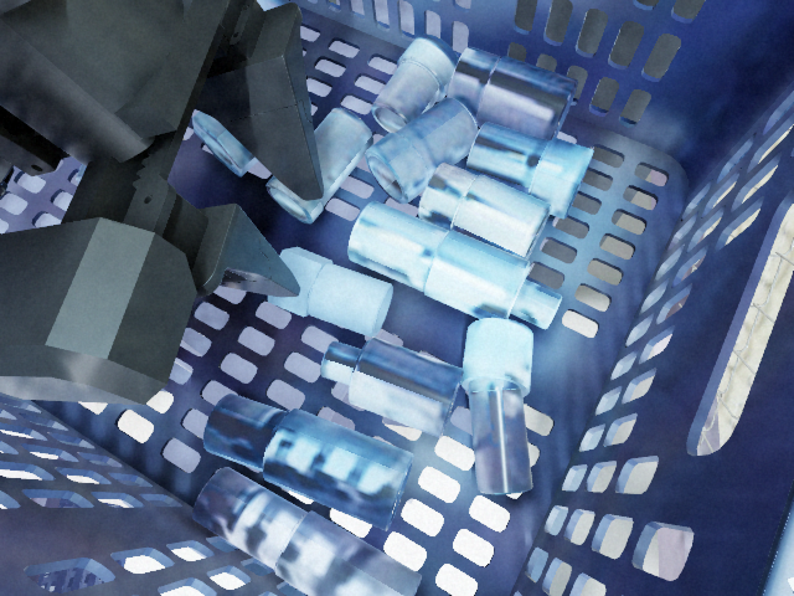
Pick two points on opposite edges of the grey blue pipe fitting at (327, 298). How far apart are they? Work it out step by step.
Physical span ≈ 2.7 cm
Opposite edges: (319, 319), (340, 267)
Apparent span = √((340 − 319)² + (319 − 267)²) = 56 px
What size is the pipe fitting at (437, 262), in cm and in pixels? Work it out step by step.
Physical span ≈ 10.3 cm
Opposite edges: (353, 228), (556, 311)
Apparent span = √((556 − 353)² + (311 − 228)²) = 219 px
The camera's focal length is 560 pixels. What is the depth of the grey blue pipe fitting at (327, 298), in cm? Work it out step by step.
Distance from the camera = focal length × physical span / apparent span = 560 × 2.7 / 56 = 27.0 cm
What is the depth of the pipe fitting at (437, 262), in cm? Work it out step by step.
Distance from the camera = focal length × physical span / apparent span = 560 × 10.3 / 219 = 26.3 cm
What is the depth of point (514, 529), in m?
0.251
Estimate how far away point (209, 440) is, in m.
0.247
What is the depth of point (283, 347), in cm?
28.6
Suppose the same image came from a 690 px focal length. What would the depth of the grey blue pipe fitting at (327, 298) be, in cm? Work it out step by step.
Distance from the camera = focal length × physical span / apparent span = 690 × 2.7 / 56 = 33.3 cm
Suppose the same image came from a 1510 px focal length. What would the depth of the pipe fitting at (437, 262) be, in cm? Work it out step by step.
Distance from the camera = focal length × physical span / apparent span = 1510 × 10.3 / 219 = 71.0 cm
